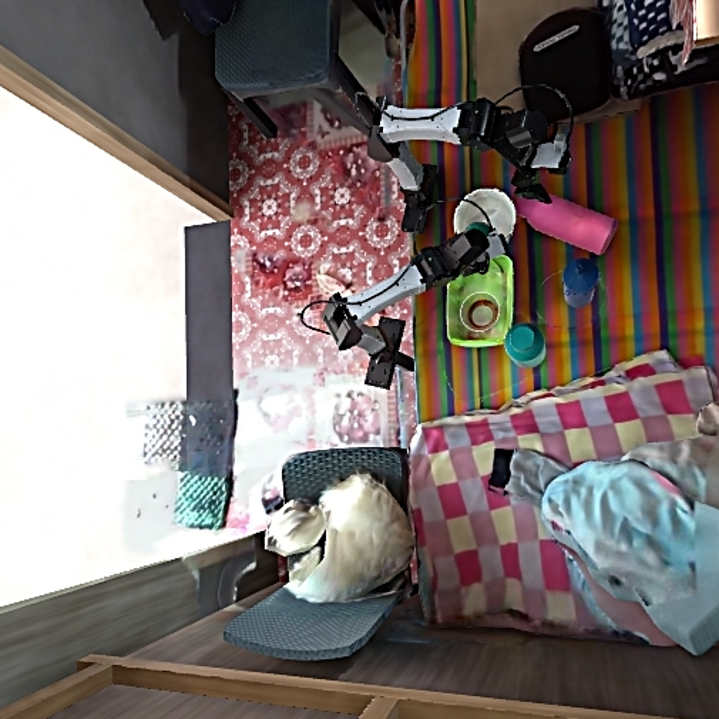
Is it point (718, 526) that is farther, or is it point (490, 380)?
point (490, 380)

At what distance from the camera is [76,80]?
1760 mm

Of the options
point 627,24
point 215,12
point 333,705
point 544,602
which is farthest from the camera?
point 215,12

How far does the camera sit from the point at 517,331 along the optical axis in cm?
145.1

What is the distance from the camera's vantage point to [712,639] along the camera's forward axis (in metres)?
1.28

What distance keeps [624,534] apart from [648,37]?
1.14 metres

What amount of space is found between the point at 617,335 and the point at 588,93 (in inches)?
25.45

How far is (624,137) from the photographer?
1671 millimetres

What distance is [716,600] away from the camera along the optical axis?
1253 mm

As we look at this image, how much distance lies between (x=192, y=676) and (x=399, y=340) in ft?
3.43

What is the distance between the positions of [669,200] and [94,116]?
62.06 inches

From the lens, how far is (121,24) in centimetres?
196.8

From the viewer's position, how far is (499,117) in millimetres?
1310

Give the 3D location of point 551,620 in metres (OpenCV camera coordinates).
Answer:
(0.502, 0.682, 1.449)

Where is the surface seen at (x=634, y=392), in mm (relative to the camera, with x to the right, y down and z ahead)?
(728, 102, 1547)

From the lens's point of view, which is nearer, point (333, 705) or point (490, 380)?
point (333, 705)

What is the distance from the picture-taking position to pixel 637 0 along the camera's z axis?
1.48m

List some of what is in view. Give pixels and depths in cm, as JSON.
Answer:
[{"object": "light blue jacket", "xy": [675, 537], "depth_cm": 128.2}, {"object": "black rounded bag", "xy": [563, 46], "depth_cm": 166.1}, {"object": "pink flask", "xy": [581, 231], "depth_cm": 158.5}]
